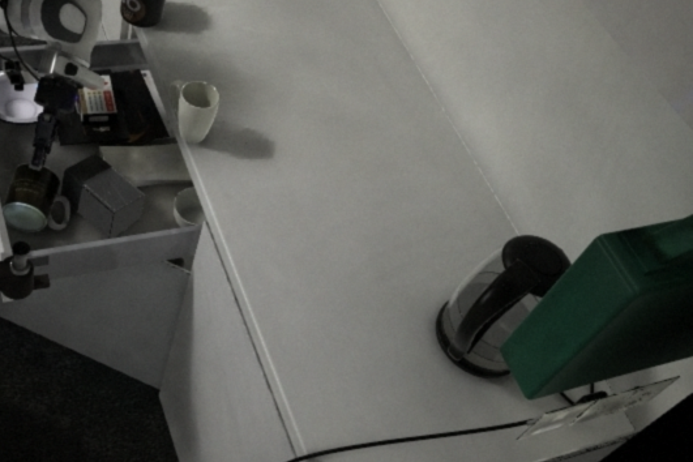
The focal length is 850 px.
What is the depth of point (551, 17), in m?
1.47
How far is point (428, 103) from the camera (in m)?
1.81
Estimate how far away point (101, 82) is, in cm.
159.1
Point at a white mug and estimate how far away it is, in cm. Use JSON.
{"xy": [196, 112], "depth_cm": 151.1}
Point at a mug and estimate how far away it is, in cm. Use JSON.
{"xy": [26, 191], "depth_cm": 158.0}
